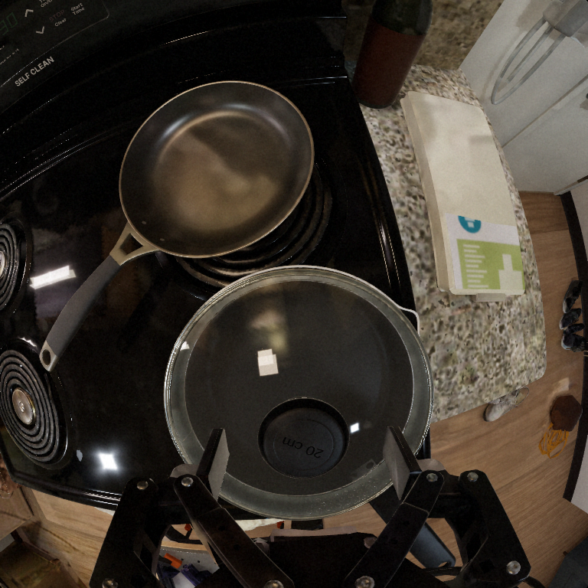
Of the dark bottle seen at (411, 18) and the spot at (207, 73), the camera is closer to the dark bottle seen at (411, 18).
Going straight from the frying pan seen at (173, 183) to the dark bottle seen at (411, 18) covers 34.2 cm.
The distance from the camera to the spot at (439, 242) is 31.2 cm.
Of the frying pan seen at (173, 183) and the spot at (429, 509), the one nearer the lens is the spot at (429, 509).
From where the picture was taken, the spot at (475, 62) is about 38.5 cm away.
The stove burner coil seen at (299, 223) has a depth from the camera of 29.4 cm.
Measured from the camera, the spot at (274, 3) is 22.3 cm away.
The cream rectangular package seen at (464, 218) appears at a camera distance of 29.8 cm.
